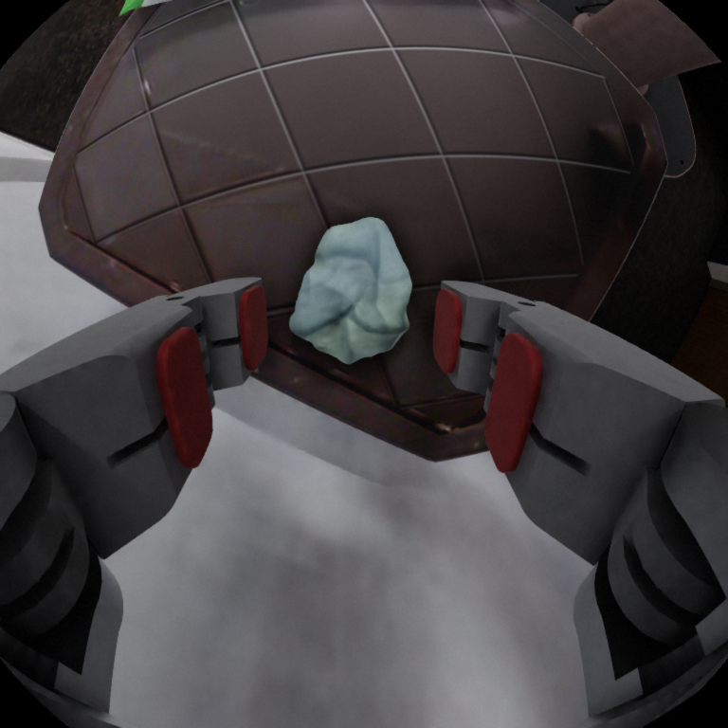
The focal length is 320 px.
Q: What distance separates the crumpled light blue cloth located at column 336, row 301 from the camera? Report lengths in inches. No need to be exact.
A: 5
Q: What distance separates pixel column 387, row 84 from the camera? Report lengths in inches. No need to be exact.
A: 5
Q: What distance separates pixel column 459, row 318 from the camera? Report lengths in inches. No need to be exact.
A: 4
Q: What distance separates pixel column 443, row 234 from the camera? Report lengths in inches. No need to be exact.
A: 6
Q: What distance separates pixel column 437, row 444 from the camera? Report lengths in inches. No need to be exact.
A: 7
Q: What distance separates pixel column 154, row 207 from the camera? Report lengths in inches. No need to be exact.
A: 5
